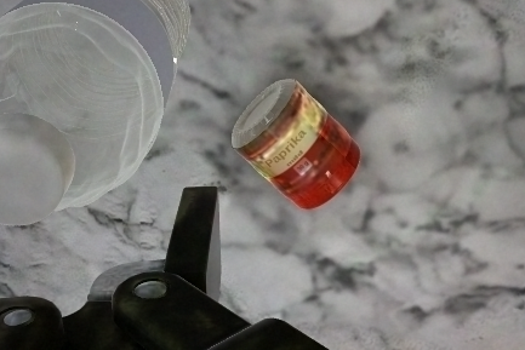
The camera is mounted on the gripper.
Question: how far to strafe and how far to raise or lower to aim at the spot at pixel (264, 303)
a) 31 mm to the right, 171 mm up
b) 31 mm to the left, 171 mm down
c) 31 mm to the left, 171 mm up
d) 31 mm to the right, 171 mm down
Answer: b

Question: teleop check: sideways distance from claw to the small jar near (274, 145)?
a) 26 mm to the right
b) 26 mm to the left
Answer: b

Question: Given the gripper's current pointing direction, how far ahead of the fingertips is the small jar near (274, 145)?
a) 109 mm
b) 69 mm
c) 171 mm
Answer: c

Question: Should the jaws be shifted right to match up with the spot at pixel (300, 313)?
a) Yes
b) No
Answer: b

